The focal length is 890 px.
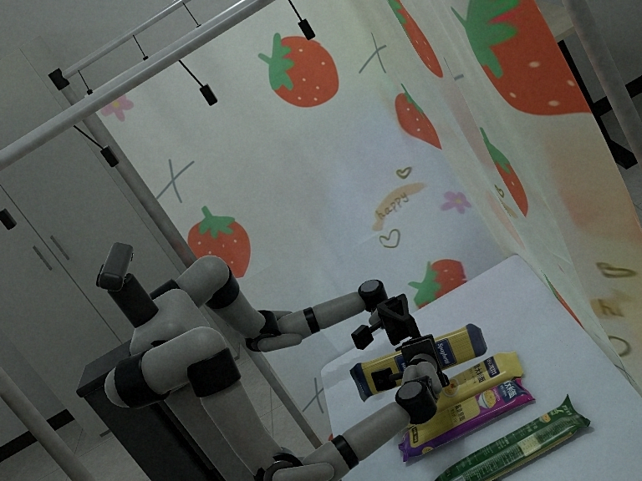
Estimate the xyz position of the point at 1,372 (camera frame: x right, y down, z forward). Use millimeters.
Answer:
(-408, 169, 1133)

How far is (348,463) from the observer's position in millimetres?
1593

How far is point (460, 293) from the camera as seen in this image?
2.307 metres

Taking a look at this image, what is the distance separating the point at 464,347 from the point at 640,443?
0.444 m

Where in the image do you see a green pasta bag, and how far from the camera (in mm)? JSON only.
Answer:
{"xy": [540, 430], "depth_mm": 1650}

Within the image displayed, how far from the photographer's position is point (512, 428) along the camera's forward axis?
68.36 inches

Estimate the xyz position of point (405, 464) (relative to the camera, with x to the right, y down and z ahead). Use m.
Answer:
(0.174, 0.461, 1.822)

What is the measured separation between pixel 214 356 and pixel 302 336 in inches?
23.64

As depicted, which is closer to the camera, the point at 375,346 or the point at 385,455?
the point at 385,455

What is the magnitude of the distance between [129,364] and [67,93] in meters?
0.797

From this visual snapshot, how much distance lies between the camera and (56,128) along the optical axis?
1.026m

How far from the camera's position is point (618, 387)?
5.487ft

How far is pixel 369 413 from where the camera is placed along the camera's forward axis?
2.057 metres

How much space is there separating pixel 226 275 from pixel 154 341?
289mm

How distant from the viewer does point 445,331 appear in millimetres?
2182

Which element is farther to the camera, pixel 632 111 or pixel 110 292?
pixel 110 292

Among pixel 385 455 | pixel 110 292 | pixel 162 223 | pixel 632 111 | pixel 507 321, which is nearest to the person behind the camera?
pixel 632 111

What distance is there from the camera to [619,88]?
3.483 feet
